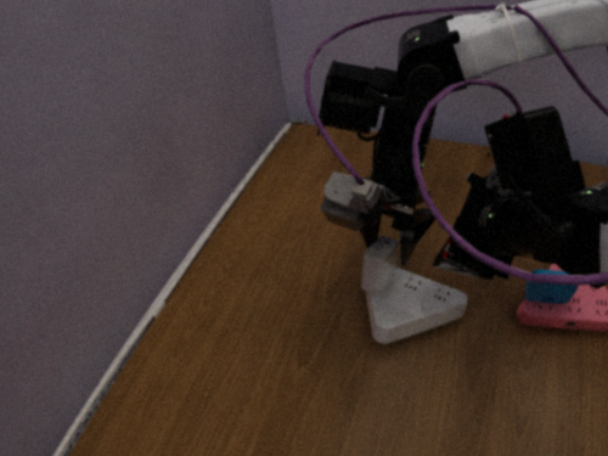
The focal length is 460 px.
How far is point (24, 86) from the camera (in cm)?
40.1
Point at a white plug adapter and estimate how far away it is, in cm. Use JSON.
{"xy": [380, 253], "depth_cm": 56.8}
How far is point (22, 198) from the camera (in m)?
0.426
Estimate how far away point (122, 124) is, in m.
0.557
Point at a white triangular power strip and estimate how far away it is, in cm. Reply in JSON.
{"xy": [403, 315], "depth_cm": 55.4}
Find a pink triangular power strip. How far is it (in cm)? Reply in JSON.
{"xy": [576, 310], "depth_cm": 53.8}
